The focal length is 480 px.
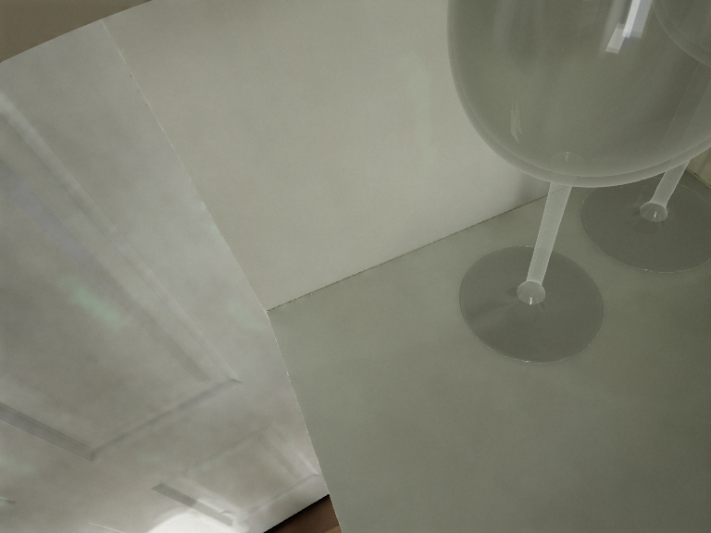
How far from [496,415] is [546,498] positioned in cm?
4.1

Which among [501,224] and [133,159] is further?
[133,159]

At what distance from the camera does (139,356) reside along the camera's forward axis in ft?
1.786

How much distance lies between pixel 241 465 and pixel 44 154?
689mm

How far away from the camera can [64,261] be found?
0.416 metres

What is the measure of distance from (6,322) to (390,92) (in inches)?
16.36

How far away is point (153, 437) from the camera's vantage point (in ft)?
2.176

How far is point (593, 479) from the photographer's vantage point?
8.43 inches

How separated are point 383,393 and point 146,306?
342mm

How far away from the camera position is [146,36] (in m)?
0.158

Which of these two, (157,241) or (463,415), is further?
(157,241)

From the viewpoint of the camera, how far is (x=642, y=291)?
10.43 inches

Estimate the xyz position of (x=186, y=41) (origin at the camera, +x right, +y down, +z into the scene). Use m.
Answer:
(-0.058, -0.077, 0.164)

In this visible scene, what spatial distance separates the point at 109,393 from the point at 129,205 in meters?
0.276

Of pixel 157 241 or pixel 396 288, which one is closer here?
pixel 396 288

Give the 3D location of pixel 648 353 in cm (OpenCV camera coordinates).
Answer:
(14.9, 4.4, 24.4)

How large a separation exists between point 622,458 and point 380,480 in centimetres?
11.0

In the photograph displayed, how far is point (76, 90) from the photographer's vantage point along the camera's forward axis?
32.4cm

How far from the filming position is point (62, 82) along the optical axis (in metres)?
0.318

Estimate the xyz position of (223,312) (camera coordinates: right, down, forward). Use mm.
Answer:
(-151, 53, 552)

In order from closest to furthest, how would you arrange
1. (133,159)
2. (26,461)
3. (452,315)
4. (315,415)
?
(315,415)
(452,315)
(133,159)
(26,461)

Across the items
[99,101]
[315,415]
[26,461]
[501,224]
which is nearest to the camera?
[315,415]

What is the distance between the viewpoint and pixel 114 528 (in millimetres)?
800
